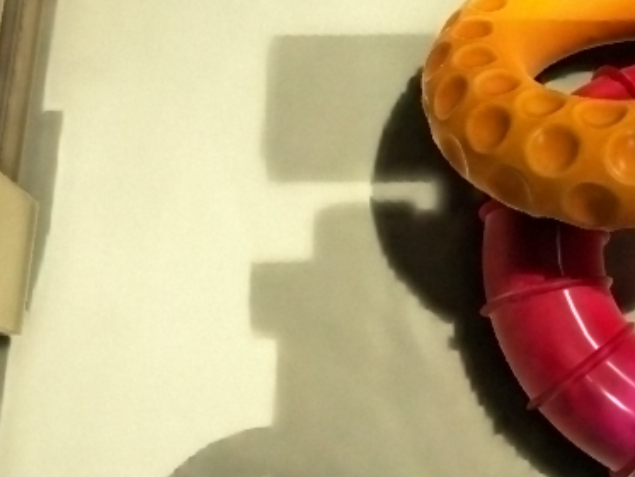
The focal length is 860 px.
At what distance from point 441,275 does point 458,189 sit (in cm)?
2.1

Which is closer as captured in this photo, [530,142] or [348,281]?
[530,142]

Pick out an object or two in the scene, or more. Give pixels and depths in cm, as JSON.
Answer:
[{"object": "orange ring", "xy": [601, 155], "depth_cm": 14.2}]

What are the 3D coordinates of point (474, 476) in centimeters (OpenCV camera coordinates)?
(3.3, 5.0, 18.4)

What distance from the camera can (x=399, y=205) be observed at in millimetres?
201

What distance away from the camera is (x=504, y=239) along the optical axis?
17.3 centimetres

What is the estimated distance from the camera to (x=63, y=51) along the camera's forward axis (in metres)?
0.216

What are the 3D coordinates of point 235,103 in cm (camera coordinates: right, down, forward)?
(-2.0, -3.3, 21.0)

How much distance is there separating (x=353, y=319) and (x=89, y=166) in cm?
7.2

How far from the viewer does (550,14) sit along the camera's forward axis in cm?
18.6

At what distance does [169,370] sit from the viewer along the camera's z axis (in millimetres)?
194

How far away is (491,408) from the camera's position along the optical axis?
18.8 cm

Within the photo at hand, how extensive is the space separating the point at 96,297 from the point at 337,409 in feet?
0.196

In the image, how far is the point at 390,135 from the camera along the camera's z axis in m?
0.205

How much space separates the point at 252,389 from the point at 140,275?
3.7 centimetres

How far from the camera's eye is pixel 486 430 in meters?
0.187

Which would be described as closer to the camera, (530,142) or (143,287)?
(530,142)

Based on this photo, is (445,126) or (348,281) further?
(348,281)
